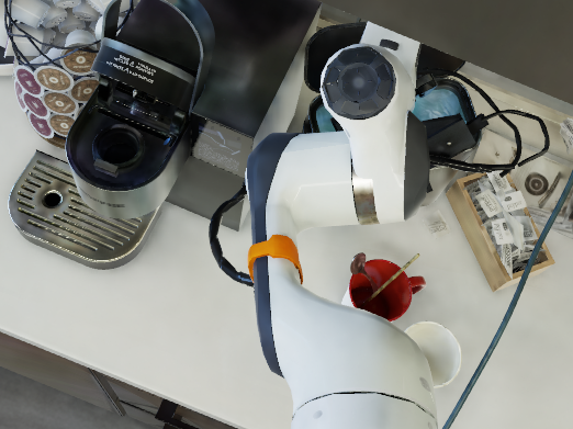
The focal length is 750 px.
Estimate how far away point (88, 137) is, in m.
0.892
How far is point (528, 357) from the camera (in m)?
1.154
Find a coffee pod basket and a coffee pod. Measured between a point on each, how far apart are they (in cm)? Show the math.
Coffee pod basket: at (57, 7), depth ≈ 106.3 cm
Coffee pod: at (21, 76), depth ≈ 101.6 cm
Gap across the image ≈ 10.5 cm
Depth gap = 106.3 − 101.6 = 4.7 cm
Distance = √(gap across the image² + depth gap²) = √(10.5² + 4.7²) = 11.5 cm
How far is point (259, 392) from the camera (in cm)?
106.2
